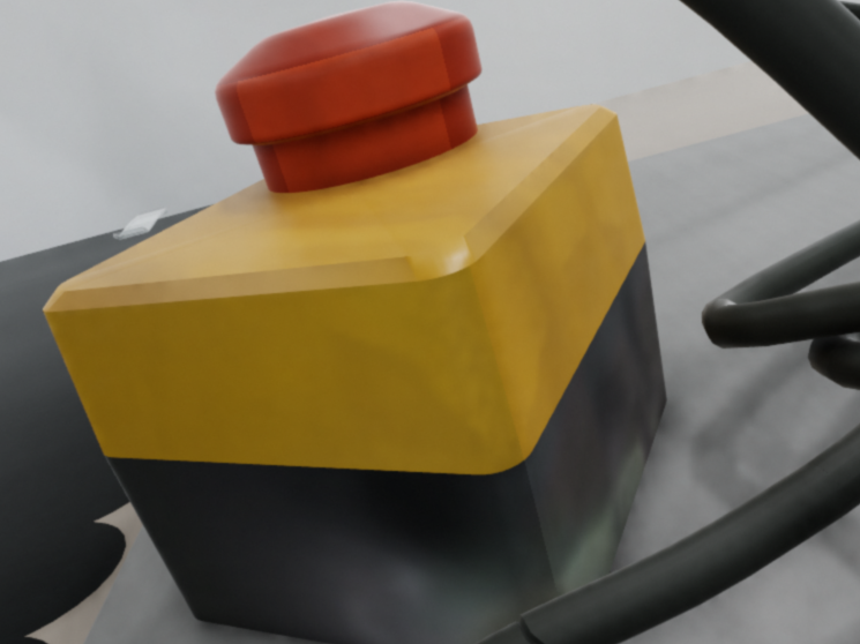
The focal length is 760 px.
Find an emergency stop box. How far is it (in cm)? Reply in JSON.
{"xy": [406, 414], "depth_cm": 8.5}
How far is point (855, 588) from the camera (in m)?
0.10
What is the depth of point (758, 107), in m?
0.37
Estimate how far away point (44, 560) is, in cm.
16.4
